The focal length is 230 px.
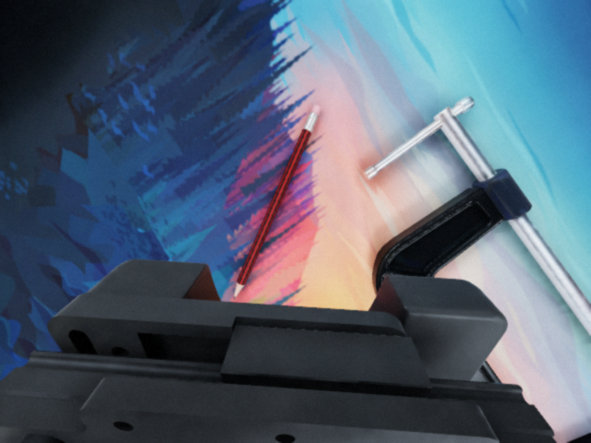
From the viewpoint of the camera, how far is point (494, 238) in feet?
0.665

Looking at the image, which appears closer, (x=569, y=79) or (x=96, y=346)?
(x=96, y=346)

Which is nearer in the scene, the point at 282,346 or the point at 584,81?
the point at 282,346

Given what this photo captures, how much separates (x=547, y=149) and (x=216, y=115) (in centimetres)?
28.4

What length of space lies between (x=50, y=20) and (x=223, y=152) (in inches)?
7.51

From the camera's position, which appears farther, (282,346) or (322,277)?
(322,277)

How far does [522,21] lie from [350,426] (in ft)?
0.991

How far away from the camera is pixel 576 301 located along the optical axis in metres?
0.187

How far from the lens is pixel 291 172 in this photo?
7.85 inches

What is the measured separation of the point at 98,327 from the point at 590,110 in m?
0.333

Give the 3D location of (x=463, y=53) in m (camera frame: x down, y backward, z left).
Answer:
(-0.139, -0.191, -0.139)

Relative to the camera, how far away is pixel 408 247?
0.635ft

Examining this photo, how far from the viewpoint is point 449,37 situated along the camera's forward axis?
190 millimetres

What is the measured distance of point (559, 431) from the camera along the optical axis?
8.49 inches

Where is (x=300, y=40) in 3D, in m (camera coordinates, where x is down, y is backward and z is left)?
(-0.153, -0.195, -0.004)

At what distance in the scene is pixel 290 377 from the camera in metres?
0.032

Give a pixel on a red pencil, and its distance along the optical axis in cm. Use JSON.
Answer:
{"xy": [315, 110], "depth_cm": 19.4}

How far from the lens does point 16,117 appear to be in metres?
0.213
